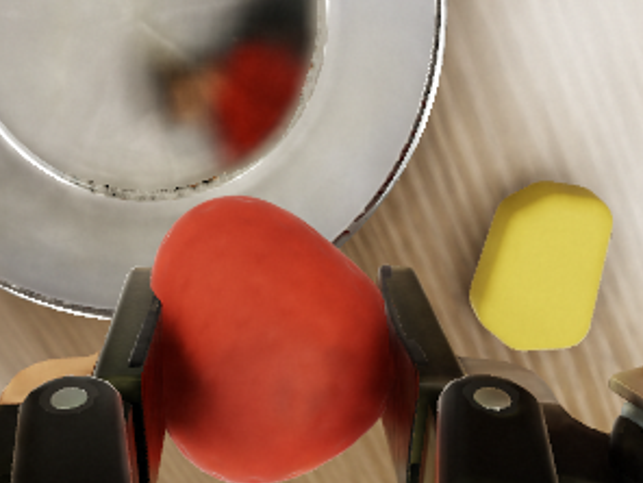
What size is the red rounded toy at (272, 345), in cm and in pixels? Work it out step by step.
True size ≈ 4.3 cm
Opposite edges: (257, 198), (287, 480)
Size in the image = √((287 − 257)² + (480 − 198)²) = 284 px
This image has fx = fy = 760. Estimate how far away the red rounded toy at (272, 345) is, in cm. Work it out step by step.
Distance from the camera = focal length × true size / size in the image = 760 × 4.3 / 284 = 11.5 cm
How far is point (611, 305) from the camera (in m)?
0.210
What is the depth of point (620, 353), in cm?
21.6
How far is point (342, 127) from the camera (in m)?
0.181
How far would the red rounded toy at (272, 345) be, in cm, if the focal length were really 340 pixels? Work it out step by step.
Distance from the camera = focal length × true size / size in the image = 340 × 4.3 / 284 = 5.1 cm
